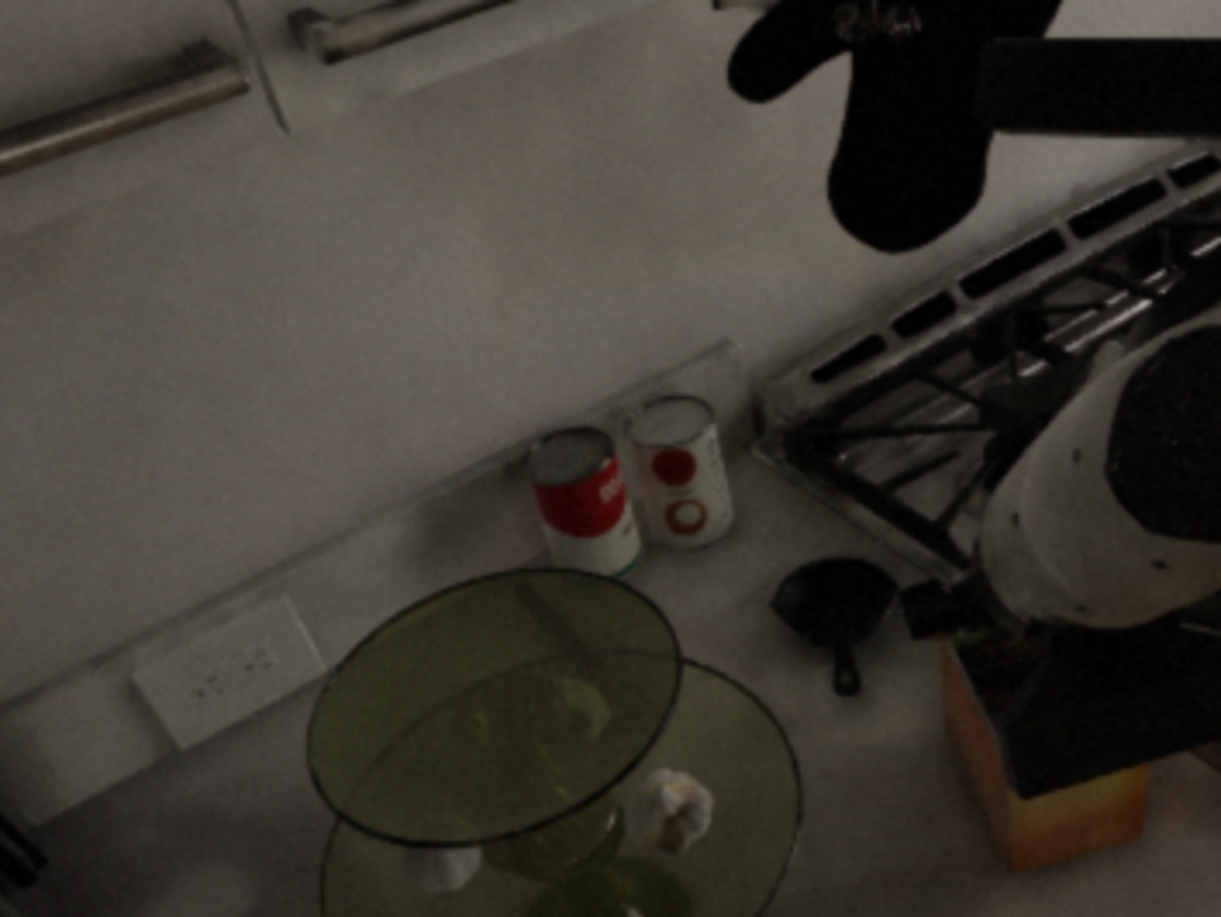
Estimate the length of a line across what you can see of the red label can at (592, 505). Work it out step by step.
True size ≈ 7.1 cm
Opposite edges: (542, 519), (626, 496)
Size in pixels = √((626 - 542)² + (519 - 496)²) = 87 px
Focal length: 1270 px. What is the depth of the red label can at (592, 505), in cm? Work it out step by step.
Depth = focal length · true size / size in pixels = 1270 · 7.1 / 87 = 103.6 cm
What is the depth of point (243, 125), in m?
0.531
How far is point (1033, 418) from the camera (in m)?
1.044
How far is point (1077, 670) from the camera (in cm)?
55.8
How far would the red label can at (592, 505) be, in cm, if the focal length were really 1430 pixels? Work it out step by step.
Depth = focal length · true size / size in pixels = 1430 · 7.1 / 87 = 116.7 cm
